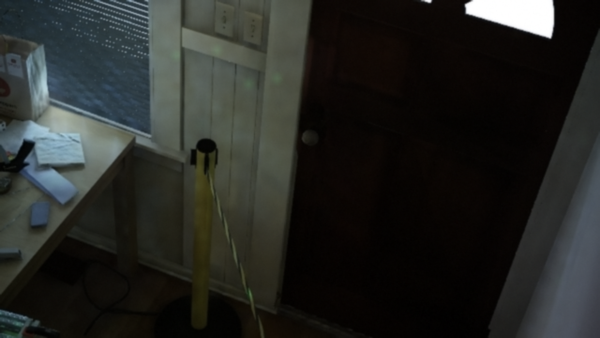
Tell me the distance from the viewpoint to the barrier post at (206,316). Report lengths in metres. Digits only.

3.67

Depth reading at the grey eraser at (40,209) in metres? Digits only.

3.12

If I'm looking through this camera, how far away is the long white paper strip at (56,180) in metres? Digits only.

3.22

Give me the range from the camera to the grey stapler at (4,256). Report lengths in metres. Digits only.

2.94

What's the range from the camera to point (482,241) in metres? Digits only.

3.19

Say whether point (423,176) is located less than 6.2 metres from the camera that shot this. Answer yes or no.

Yes

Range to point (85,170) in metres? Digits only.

3.30

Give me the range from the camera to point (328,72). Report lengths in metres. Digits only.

3.00

